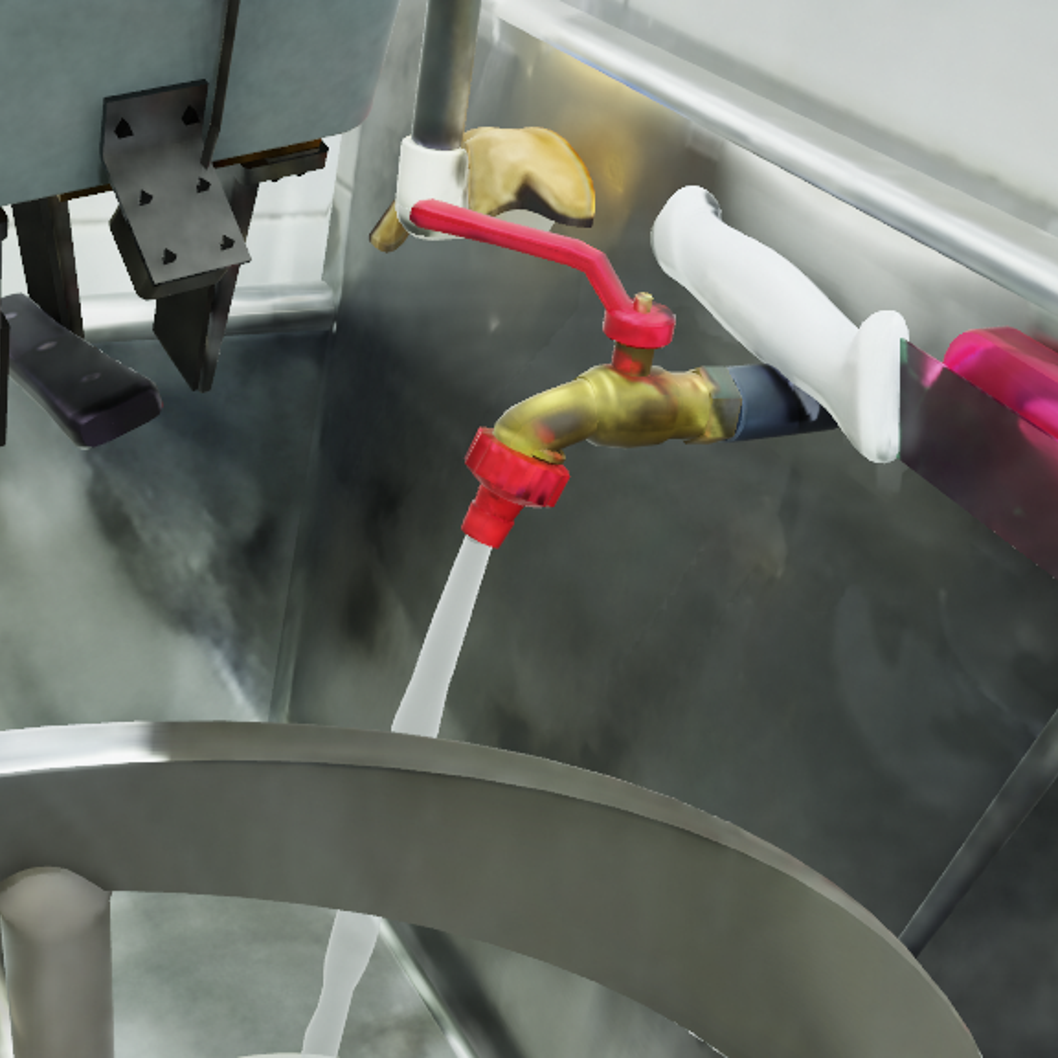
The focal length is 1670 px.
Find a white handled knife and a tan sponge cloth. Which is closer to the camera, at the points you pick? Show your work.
White handled knife: pixel (1057, 522), depth ≈ 47.9 cm
Tan sponge cloth: pixel (520, 168), depth ≈ 68.8 cm
Depths: 47.9 < 68.8
Answer: white handled knife
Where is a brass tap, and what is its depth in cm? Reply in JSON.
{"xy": [660, 412], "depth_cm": 53.6}
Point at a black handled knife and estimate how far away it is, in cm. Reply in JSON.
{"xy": [85, 408], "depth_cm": 49.4}
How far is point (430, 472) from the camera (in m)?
0.878
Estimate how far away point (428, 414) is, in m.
0.875
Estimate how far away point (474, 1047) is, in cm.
88.8
